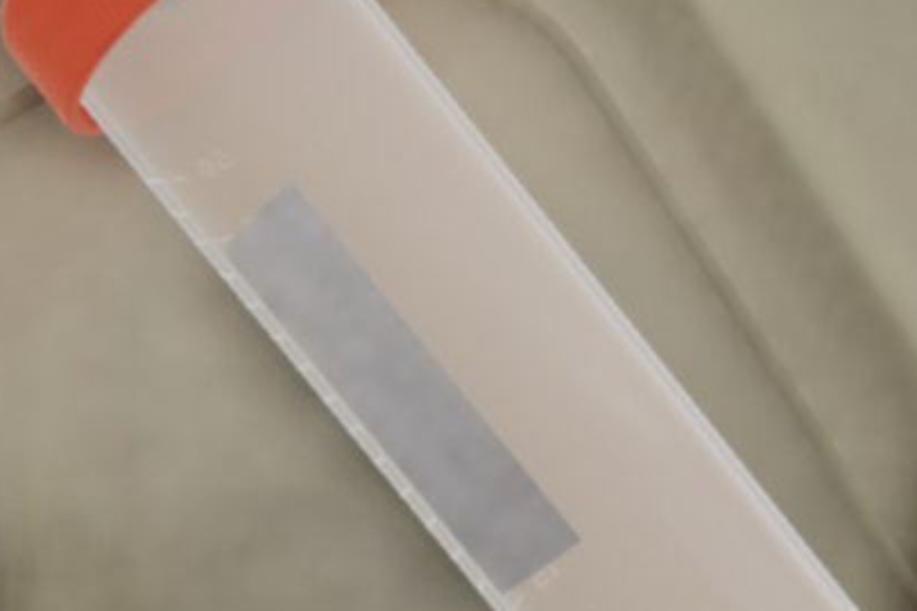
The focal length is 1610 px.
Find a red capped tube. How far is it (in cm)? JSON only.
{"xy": [331, 175], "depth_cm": 14.9}
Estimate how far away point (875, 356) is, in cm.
17.1
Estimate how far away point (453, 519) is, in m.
0.154
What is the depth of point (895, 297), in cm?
16.4
